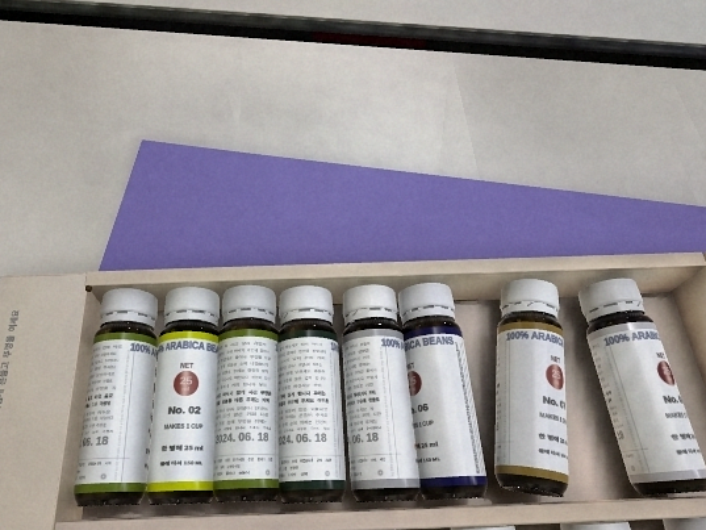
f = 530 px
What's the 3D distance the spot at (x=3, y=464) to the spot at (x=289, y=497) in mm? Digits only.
97
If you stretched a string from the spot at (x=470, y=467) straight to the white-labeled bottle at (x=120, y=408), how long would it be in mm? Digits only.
123
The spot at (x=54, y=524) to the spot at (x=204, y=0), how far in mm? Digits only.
276
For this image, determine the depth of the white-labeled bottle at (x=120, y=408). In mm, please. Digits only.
180
